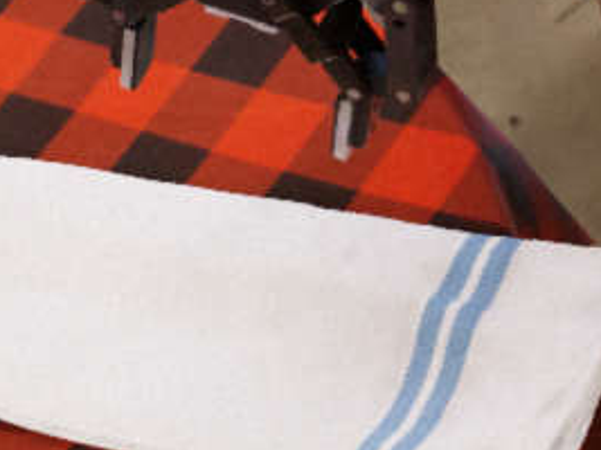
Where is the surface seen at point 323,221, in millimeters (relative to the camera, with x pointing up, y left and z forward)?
(1, -10, 1291)

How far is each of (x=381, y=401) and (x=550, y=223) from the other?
18.3 cm

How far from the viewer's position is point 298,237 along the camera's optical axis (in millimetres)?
1286

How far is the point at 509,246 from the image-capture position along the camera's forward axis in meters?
1.257

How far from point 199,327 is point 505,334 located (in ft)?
0.459

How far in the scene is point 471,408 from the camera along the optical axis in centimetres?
120.7

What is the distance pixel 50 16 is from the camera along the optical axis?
1.453 metres

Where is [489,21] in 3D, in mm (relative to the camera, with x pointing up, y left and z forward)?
(166, -154, 2460)

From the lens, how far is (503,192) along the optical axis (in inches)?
51.55

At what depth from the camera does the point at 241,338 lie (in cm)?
127.1

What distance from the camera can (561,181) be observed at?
7.605 feet

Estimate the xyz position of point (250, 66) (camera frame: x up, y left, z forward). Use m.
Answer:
(0.073, 0.023, 1.387)

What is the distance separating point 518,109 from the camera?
2383 millimetres

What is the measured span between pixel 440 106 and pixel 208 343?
15.4 cm

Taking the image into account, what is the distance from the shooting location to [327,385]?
4.066 feet

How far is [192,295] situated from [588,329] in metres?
0.181
